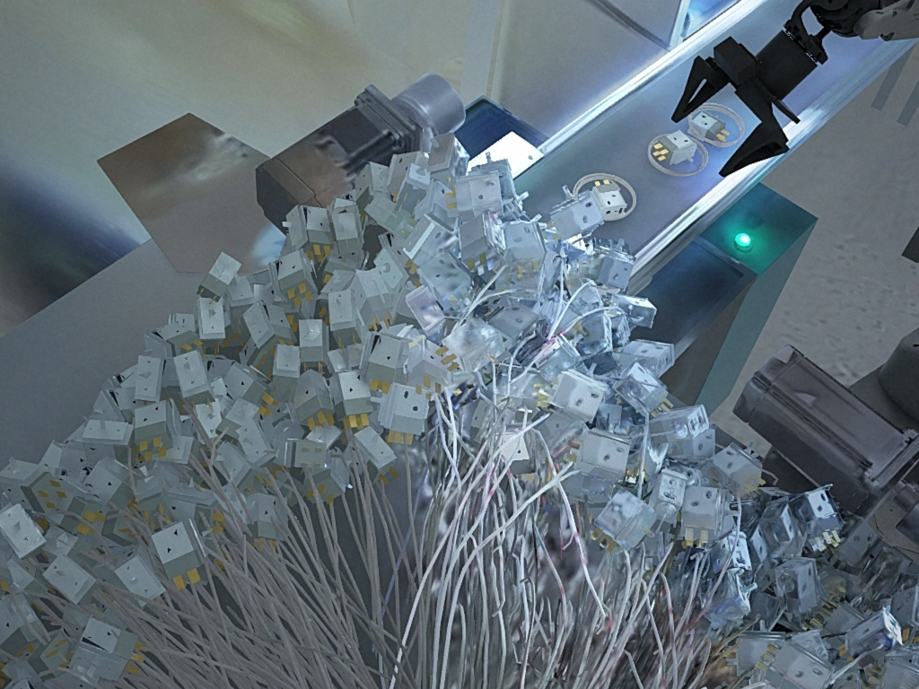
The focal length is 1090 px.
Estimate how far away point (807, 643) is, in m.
0.933
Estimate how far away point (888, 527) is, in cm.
183.8
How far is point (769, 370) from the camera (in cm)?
111.7
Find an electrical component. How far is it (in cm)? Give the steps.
Position in the image: (680, 150)
Opposite edges: (652, 140), (702, 168)
Size in pixels = sqrt((702 - 652)^2 + (168 - 140)^2) = 57 px
Real size: about 8.2 cm
Distance = focal length * real size / size in pixels = 1090 * 8.2 / 57 = 156.8 cm
